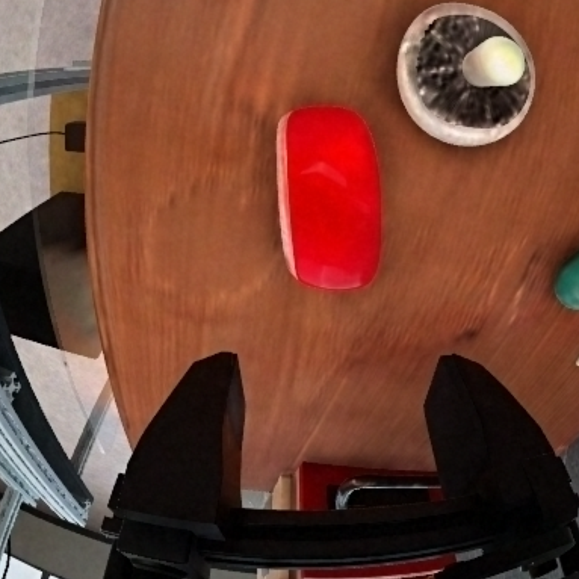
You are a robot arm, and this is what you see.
Prompt: Of the point at (532, 108) and the point at (557, 235), which has the smaller depth?
Response: the point at (532, 108)

Prompt: Estimate how far from the lens the point at (257, 328) is.
Response: 15.9 cm

Prompt: Which has the larger depth value, the point at (287, 303) or the point at (106, 121)?
Response: the point at (287, 303)

